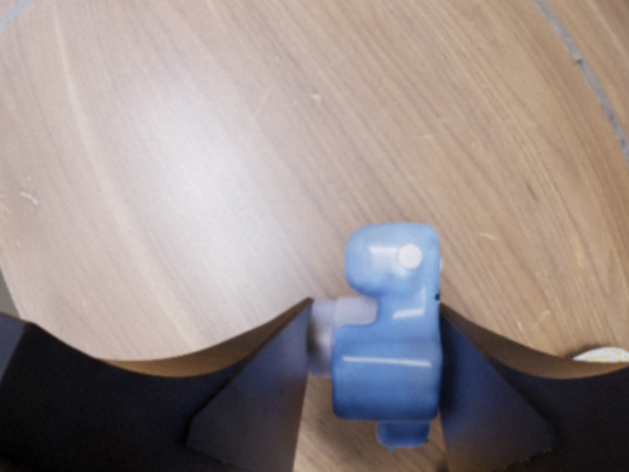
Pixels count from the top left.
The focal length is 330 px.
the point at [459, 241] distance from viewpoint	0.17 metres
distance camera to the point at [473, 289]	0.17 metres
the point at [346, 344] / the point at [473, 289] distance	0.12 metres
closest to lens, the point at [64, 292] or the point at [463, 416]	the point at [463, 416]
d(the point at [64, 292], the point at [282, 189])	0.15 metres
